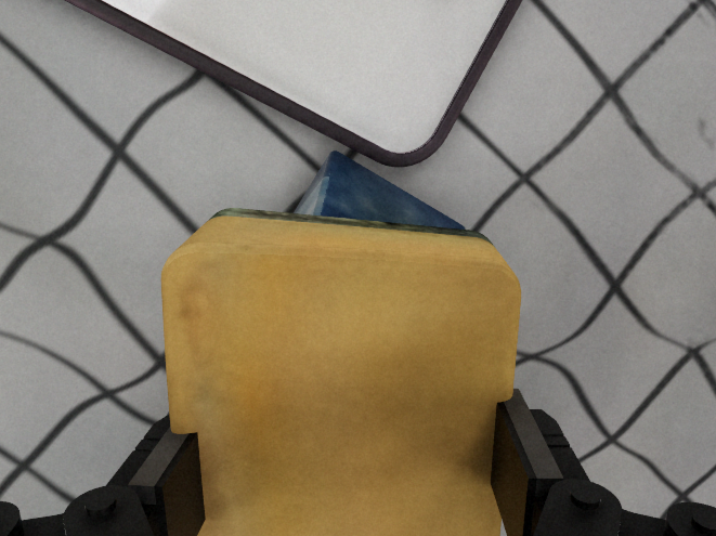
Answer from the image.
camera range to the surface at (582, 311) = 21 centimeters
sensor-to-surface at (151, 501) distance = 11 centimeters
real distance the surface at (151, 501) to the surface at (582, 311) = 15 centimeters
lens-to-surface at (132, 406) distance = 20 centimeters
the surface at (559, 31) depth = 18 centimeters
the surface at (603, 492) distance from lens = 11 centimeters
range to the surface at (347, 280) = 13 centimeters
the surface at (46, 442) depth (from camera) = 20 centimeters
